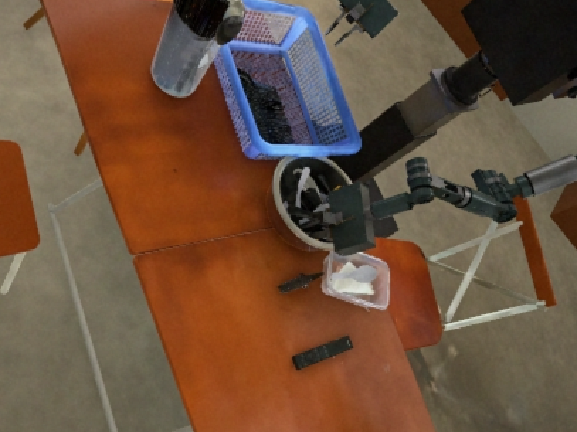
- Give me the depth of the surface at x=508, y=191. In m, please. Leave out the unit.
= 1.41
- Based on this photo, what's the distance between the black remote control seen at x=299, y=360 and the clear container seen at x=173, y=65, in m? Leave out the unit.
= 0.74
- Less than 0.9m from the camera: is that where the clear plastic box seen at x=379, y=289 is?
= no
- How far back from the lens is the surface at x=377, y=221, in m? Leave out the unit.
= 2.37
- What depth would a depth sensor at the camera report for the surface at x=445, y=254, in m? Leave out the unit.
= 2.08
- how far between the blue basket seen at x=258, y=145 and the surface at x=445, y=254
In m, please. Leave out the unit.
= 1.07
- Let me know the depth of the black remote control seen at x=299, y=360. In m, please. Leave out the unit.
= 1.24
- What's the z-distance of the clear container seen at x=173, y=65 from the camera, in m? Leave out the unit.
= 1.27
